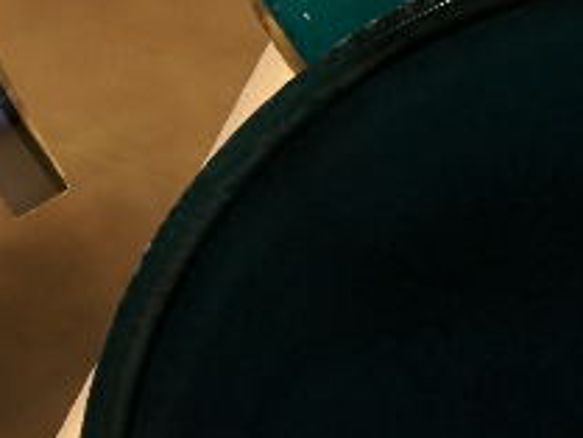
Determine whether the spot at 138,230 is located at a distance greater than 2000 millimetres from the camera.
no
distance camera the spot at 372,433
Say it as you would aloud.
five hundred eighty-four millimetres
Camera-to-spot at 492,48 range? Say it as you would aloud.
five hundred fifty-seven millimetres
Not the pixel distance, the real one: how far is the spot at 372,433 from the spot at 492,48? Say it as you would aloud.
forty-eight millimetres
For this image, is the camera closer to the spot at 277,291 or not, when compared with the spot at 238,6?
yes
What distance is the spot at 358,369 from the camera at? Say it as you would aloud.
five hundred seventy-six millimetres
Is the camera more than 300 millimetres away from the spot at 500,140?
yes
